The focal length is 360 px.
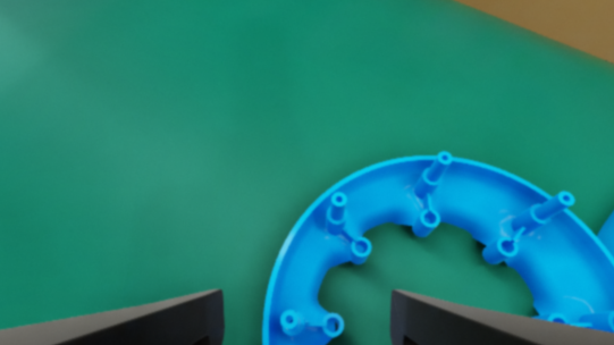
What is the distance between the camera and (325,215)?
127mm

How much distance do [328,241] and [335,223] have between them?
0.54 inches

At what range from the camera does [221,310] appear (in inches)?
3.99

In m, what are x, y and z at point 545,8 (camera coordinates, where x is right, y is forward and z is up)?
(0.118, 0.177, 0.081)

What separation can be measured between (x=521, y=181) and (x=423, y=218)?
0.116ft

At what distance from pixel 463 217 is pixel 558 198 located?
37 millimetres

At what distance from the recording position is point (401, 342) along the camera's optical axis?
0.298ft

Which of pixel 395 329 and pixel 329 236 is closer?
pixel 395 329

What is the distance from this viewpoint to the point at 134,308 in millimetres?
66

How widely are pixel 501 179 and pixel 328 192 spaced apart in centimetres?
6.1

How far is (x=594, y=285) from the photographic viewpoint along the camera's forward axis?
0.114 metres

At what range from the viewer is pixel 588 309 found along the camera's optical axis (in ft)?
0.369

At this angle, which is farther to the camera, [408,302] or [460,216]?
[460,216]

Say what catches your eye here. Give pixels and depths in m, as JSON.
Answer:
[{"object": "blue plastic ring", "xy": [325, 236], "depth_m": 0.126}]

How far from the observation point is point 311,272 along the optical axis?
0.124 m

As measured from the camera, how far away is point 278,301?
0.113 metres

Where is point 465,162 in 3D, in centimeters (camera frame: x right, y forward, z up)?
(5.6, 12.5, 0.3)
